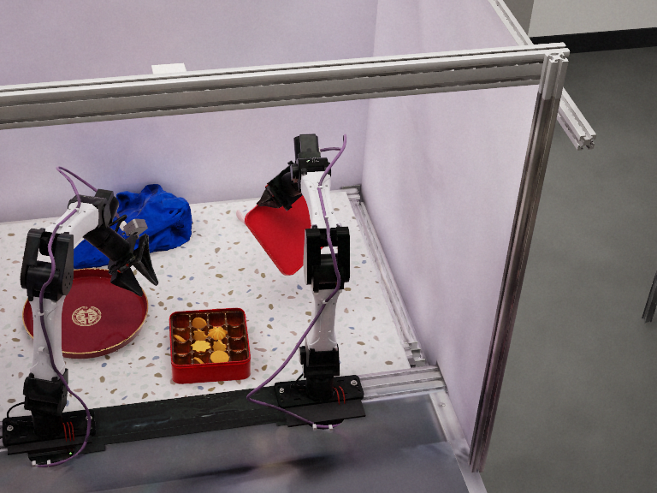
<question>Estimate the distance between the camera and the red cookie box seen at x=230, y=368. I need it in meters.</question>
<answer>2.64 meters.</answer>
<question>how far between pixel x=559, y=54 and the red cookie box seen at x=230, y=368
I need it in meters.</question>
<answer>1.16 meters.</answer>
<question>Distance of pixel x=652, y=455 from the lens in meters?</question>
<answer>3.57 meters.</answer>
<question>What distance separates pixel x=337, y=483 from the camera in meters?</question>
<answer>2.45 meters.</answer>
